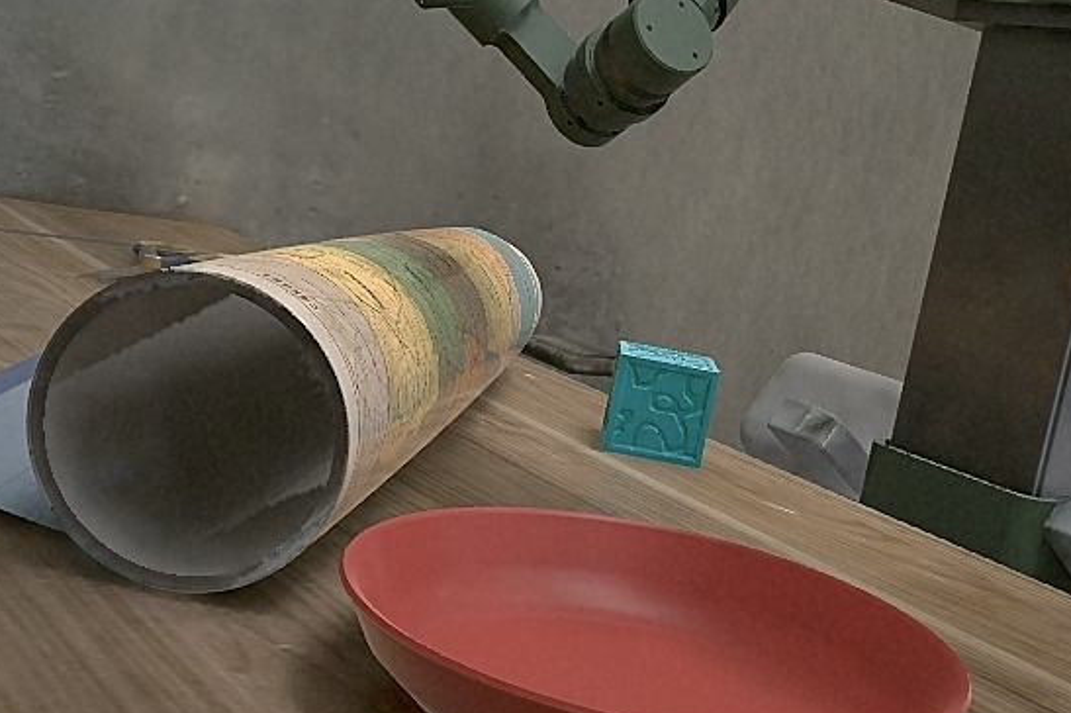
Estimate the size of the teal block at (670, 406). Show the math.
True size ~ 5.2 cm
Edges: (609, 394), (710, 415)
Size in pixels = sqrt((710 - 609)**2 + (415 - 394)**2) = 103 px
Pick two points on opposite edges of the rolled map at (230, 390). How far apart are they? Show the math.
True size ~ 10.3 cm
Edges: (155, 270), (321, 534)
Size in pixels = sqrt((321 - 155)**2 + (534 - 270)**2) = 312 px
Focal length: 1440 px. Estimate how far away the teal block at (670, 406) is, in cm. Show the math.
Distance from the camera = focal length * true size / size in pixels = 1440 * 5.2 / 103 = 72.7 cm
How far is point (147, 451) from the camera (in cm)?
47.1
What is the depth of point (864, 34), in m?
1.846
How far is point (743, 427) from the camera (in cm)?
119.7
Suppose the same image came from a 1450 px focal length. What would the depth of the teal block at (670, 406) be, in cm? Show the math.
Distance from the camera = focal length * true size / size in pixels = 1450 * 5.2 / 103 = 73.2 cm
